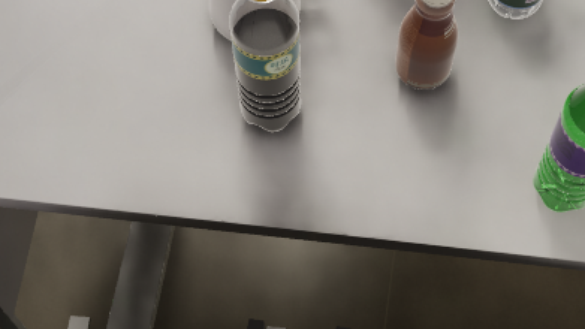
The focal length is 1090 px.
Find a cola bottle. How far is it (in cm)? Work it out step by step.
Location: (267, 38)
Edges: (232, 47), (299, 44)
Apparent size = sqrt((299 - 232)**2 + (47 - 44)**2) = 67 px
True size ~ 5.8 cm
Distance = focal length * true size / apparent size = 1090 * 5.8 / 67 = 94.4 cm
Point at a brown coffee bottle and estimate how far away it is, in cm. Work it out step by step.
Location: (436, 15)
Edges: (401, 25), (457, 32)
Apparent size = sqrt((457 - 401)**2 + (32 - 25)**2) = 56 px
True size ~ 5.4 cm
Distance = focal length * true size / apparent size = 1090 * 5.4 / 56 = 105.1 cm
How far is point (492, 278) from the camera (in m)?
1.786
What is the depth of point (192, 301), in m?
1.725
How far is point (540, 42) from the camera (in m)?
1.151
